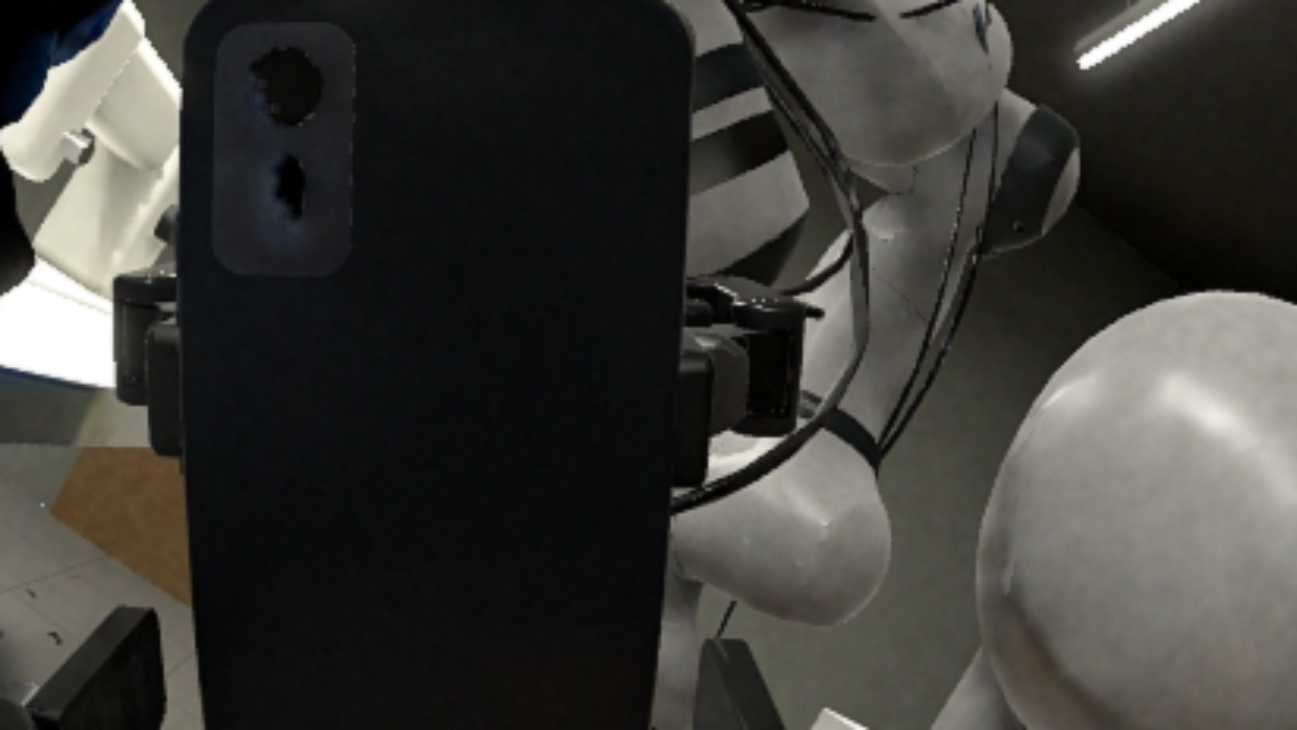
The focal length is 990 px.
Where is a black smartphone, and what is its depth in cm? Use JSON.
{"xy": [363, 212], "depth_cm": 14.1}
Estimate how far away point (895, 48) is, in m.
0.494
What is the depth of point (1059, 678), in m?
0.150
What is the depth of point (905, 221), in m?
0.699
